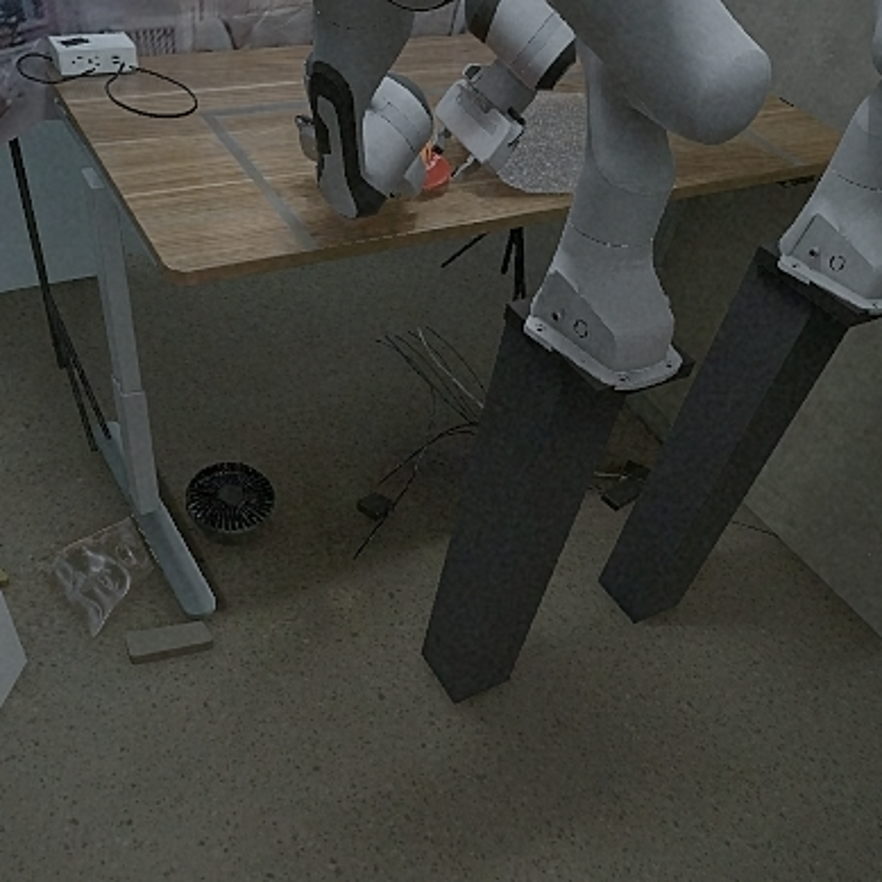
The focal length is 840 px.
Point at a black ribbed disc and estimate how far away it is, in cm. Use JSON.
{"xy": [227, 506], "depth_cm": 196.2}
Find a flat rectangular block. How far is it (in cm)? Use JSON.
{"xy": [155, 642], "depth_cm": 174.5}
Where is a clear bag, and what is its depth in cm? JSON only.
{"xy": [82, 588], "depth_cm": 184.4}
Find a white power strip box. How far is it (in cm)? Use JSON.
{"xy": [73, 55], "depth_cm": 150.5}
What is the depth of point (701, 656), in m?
1.93
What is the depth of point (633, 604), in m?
1.94
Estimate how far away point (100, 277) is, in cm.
154.5
